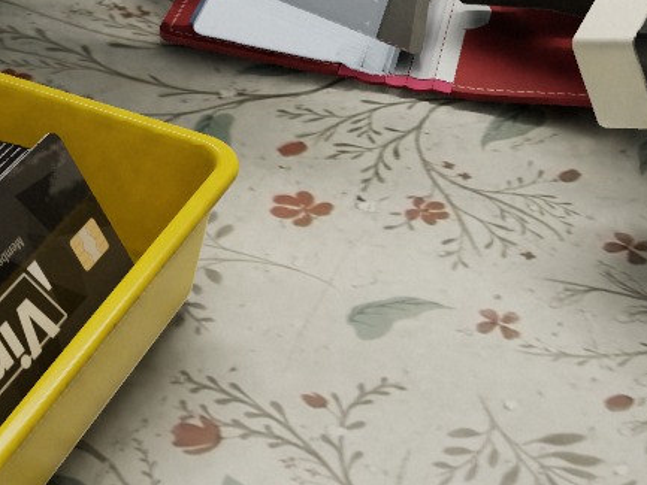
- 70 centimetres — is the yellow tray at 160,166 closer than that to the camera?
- Yes
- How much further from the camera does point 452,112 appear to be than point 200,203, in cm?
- 12.0 centimetres
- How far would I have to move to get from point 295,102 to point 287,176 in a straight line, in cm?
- 4.1 centimetres
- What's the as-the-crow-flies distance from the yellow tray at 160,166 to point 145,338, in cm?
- 4.6 centimetres
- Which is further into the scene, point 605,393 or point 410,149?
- Point 410,149
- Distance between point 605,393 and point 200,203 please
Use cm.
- 11.2 centimetres
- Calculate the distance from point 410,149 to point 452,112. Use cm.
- 2.7 centimetres
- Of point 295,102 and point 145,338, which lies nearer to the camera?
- Point 145,338
